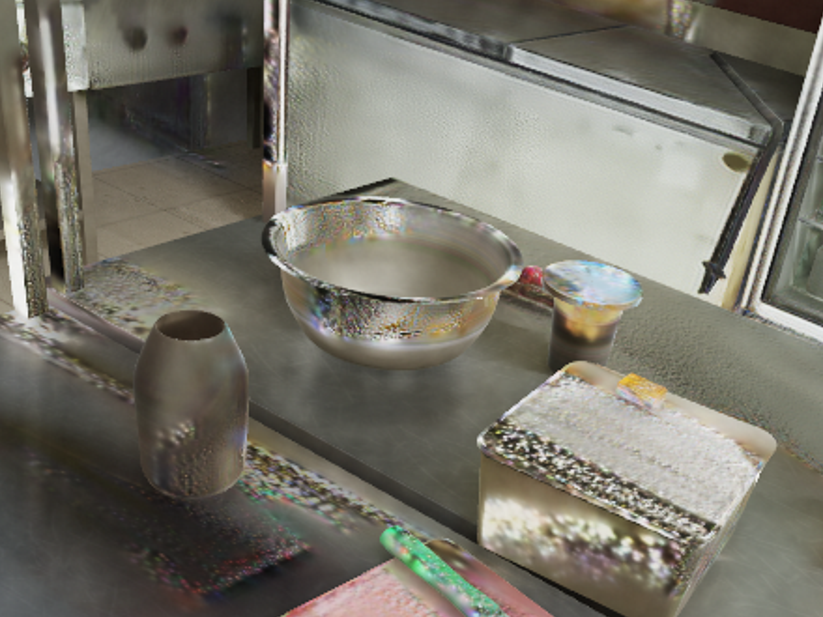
Input: What is the true 3D distance from the steel bowl at column 389, row 286 to the rectangular container at column 605, row 438?
Output: approximately 48.9 cm
Input: Would you mind estimating how wide the steel bowl at column 389, row 286 is?
Output: approximately 23.7 cm
Input: How wide do my fingers need to spread to hold the brown container at column 169, row 393?
Output: approximately 9.0 cm
Input: How big is the brown container at column 169, row 393 along its longest side?
Output: approximately 15.8 cm
Input: Guess how far the brown container at column 169, row 393 is from the lens.
Output: approximately 81.4 cm
Input: From the camera's point of view, which is nearer: the steel bowl at column 389, row 286 or the rectangular container at column 605, row 438?
Output: the rectangular container
